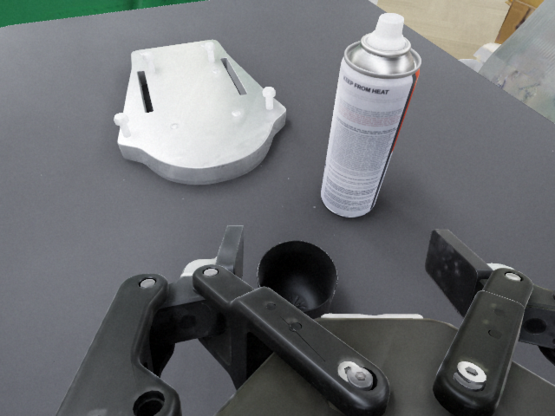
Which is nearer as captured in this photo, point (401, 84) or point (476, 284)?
point (476, 284)

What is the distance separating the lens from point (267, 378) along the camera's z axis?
77 mm

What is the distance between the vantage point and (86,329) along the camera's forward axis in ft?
0.821

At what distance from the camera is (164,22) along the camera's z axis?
1.980 feet

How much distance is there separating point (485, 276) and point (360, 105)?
14.5 cm

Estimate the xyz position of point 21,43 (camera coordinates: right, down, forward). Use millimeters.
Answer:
(-408, -262, 546)

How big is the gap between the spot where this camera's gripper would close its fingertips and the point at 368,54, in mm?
124

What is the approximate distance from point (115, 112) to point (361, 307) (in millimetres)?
368

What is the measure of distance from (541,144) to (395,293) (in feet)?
0.924

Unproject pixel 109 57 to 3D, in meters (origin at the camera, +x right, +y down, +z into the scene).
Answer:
(-0.254, -0.228, 0.519)

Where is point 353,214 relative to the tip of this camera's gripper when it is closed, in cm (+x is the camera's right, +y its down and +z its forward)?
(4.3, -0.6, 14.2)

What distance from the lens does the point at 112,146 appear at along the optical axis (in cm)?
38.4

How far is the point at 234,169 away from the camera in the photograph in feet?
1.138

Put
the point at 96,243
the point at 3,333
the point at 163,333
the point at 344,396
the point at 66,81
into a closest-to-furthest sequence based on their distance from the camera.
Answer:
1. the point at 344,396
2. the point at 163,333
3. the point at 3,333
4. the point at 96,243
5. the point at 66,81

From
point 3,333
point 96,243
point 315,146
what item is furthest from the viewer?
point 315,146

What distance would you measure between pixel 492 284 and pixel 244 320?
0.260ft

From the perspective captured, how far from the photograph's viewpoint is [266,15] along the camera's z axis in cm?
63.1

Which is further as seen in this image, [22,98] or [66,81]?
[66,81]

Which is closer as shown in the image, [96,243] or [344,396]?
[344,396]

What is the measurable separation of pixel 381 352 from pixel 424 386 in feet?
0.038

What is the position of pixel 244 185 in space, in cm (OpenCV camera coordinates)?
(-3.4, -2.2, 34.7)

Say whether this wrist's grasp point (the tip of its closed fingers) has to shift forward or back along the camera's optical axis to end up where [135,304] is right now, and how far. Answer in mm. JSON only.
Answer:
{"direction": "back", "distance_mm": 75}

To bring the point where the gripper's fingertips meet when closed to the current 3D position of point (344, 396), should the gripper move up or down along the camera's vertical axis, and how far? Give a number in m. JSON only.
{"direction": "down", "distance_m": 0.025}

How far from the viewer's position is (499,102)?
1.476ft

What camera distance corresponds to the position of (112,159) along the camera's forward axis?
37.0cm

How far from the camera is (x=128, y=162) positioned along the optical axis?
14.47 inches
